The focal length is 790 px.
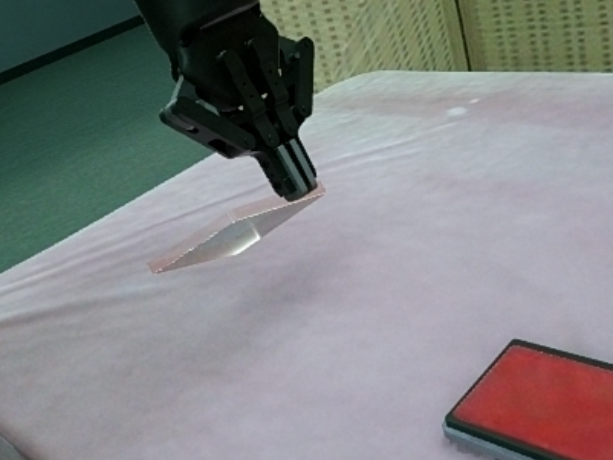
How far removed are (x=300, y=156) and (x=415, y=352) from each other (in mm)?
153

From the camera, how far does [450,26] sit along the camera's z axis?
55.21 inches

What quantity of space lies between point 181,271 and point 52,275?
155mm

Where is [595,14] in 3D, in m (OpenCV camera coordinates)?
(0.439, -0.328, 1.190)

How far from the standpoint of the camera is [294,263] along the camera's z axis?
686 mm

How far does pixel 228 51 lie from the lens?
0.498 meters

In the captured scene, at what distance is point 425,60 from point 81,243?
83.0 cm

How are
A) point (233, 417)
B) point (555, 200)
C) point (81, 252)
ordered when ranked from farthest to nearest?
point (81, 252), point (555, 200), point (233, 417)

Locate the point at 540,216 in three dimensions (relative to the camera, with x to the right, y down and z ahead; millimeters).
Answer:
(192, -11, 647)

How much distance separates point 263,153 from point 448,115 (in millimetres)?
431

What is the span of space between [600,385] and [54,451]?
35.7 cm

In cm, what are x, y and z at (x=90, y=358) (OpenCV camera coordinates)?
(-17.3, 10.3, 63.7)

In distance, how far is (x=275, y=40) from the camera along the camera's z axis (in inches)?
20.94

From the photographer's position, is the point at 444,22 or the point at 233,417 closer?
the point at 233,417

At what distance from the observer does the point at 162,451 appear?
513 millimetres

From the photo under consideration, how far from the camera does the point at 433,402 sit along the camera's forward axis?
0.486 metres

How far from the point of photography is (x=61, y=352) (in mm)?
658

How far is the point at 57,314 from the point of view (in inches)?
28.36

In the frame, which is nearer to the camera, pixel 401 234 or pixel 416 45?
pixel 401 234

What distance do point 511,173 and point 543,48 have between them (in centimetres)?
64.7

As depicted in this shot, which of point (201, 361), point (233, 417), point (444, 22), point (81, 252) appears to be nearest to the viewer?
point (233, 417)

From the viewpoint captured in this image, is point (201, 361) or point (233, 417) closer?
point (233, 417)

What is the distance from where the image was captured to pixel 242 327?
618mm
